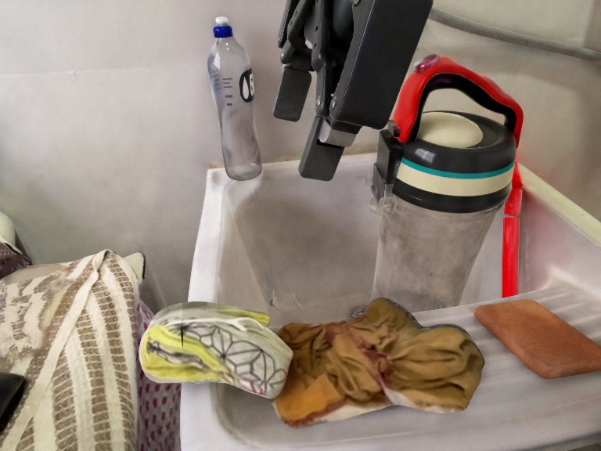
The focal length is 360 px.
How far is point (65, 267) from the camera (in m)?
0.554
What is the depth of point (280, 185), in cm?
59.6
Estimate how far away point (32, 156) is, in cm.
54.1
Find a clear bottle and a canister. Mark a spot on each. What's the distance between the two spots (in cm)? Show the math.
Clear bottle: pixel (232, 104), depth ≈ 48.2 cm
Canister: pixel (457, 190), depth ≈ 39.6 cm
Gap across the image ≈ 29.3 cm
Depth gap = 48.2 - 39.6 = 8.6 cm
Straight-line distance = sqrt(gap across the image^2 + depth gap^2) = sqrt(29.3^2 + 8.6^2) = 30.5 cm
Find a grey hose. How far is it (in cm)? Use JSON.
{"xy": [440, 14], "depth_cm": 48.3}
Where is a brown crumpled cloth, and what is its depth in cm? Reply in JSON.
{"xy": [344, 361], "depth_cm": 30.6}
